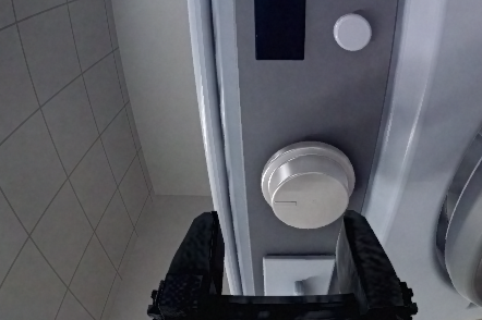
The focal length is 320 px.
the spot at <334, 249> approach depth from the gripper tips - 3.7 cm
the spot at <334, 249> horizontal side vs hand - Right
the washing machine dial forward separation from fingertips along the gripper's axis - 1.7 cm
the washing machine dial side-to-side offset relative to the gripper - Right: 0.5 cm
